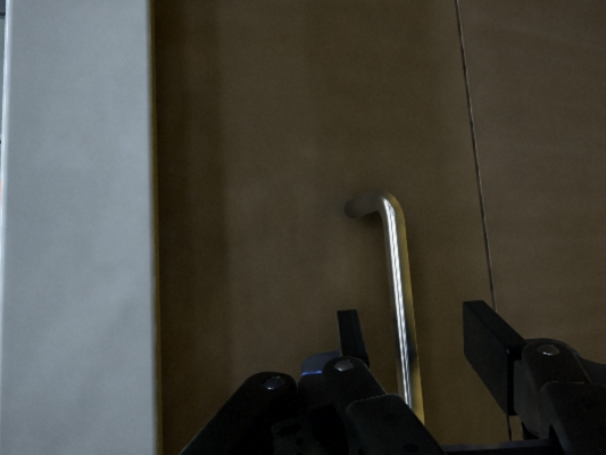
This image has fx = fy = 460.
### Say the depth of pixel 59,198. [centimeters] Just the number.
12.3

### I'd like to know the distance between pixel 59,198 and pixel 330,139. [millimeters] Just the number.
112

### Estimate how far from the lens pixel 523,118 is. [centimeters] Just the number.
25.2

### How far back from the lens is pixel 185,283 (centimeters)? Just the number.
16.4

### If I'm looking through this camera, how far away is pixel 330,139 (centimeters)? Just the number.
19.9

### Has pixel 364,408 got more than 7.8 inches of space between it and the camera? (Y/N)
N.

